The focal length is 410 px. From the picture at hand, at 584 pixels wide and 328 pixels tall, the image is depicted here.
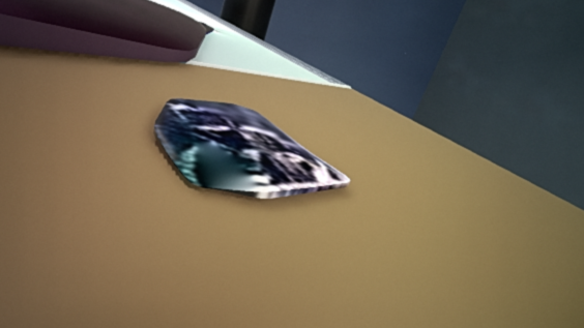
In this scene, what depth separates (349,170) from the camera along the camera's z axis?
0.26 meters

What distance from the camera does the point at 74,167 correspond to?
0.535 feet

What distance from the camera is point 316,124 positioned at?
329 mm

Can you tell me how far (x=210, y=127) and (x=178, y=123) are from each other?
1.8 centimetres

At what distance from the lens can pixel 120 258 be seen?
0.413ft

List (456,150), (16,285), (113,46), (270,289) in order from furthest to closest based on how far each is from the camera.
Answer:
(456,150) > (113,46) > (270,289) > (16,285)

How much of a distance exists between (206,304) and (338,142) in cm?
20.2

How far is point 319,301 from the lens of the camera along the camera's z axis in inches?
5.43

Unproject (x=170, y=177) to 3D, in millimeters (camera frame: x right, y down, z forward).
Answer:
(-55, 6, 180)

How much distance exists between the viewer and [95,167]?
168 mm

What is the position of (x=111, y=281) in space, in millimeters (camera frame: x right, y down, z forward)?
(-52, 34, 116)

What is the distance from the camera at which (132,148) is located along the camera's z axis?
19.3 cm

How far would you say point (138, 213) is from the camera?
14.9cm

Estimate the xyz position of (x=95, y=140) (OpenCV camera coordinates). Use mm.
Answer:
(-93, -11, 189)

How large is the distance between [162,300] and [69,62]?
9.00 inches

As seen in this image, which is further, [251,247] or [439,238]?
[439,238]

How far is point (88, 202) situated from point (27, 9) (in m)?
0.20

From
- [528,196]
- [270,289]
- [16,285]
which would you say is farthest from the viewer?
[528,196]

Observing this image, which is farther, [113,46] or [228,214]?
[113,46]

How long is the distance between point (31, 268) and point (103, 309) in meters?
0.03

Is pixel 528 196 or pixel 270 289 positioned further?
pixel 528 196

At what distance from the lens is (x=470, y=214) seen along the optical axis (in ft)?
0.84

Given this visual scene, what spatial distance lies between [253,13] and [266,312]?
98.0cm
